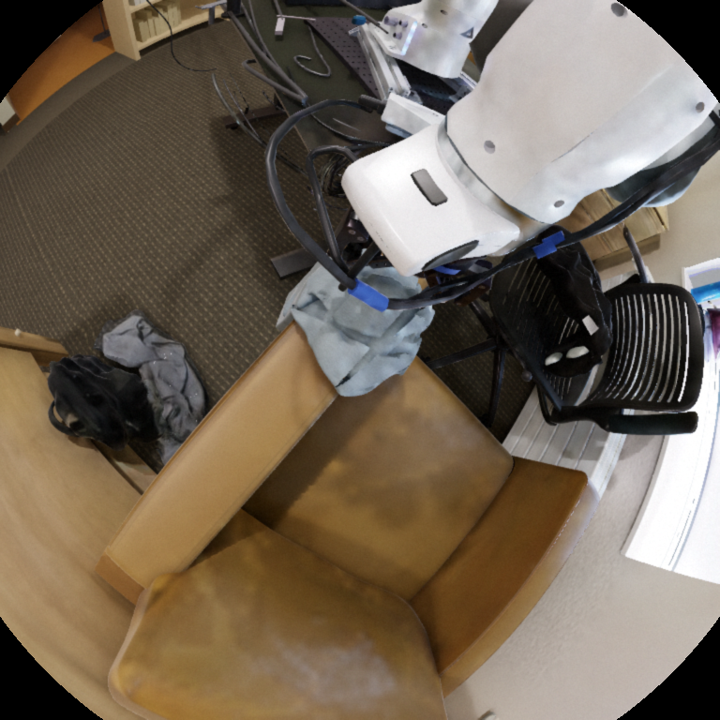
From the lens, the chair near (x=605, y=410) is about 58.8 centimeters away.
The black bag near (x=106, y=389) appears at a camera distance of 68.4 centimeters.
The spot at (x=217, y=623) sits 25.5 centimeters from the camera.
